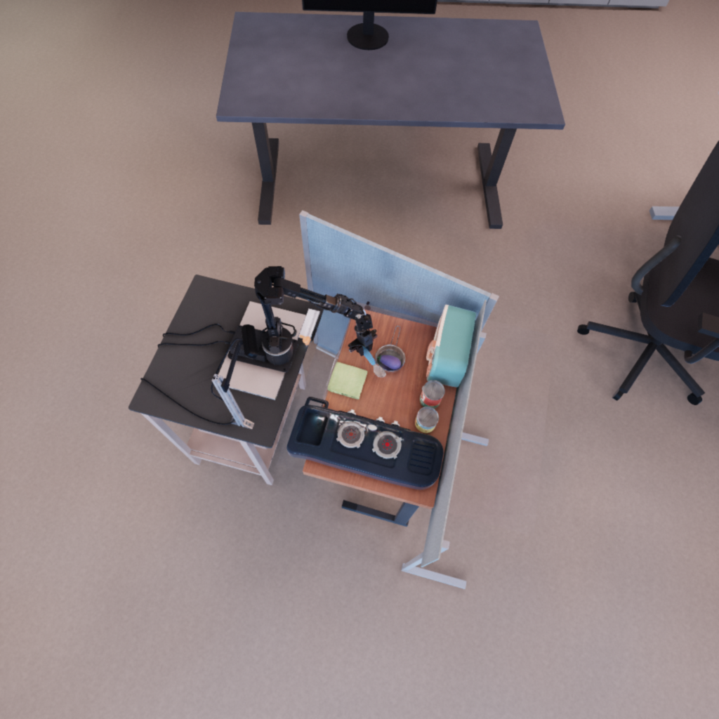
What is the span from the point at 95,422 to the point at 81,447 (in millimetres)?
123

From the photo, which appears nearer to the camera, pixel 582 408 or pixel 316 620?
pixel 316 620

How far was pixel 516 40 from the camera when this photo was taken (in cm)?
240.5

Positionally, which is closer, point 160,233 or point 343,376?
point 343,376

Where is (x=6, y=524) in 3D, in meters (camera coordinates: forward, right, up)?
(2.063, -1.459, -0.681)

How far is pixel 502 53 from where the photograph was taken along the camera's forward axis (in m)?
2.357

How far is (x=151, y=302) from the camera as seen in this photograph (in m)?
2.552

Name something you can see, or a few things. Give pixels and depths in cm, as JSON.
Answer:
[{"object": "teal toy microwave", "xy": [454, 333], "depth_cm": 152.0}, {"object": "dark toy stove", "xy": [325, 434], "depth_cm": 148.0}, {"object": "green cloth", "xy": [345, 375], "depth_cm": 160.7}]

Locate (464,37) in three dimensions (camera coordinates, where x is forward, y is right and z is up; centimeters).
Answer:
(240.4, 50.6, 155.1)

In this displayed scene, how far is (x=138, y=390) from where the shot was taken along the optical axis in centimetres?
157.9

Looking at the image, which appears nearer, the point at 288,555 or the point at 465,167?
the point at 288,555

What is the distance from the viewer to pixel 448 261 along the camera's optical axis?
107.02 inches

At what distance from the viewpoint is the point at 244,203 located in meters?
2.860

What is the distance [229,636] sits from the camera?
1908mm

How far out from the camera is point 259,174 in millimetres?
2961

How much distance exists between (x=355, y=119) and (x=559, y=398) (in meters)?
1.571

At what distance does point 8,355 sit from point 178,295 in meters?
0.836

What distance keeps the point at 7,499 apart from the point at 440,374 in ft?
6.265
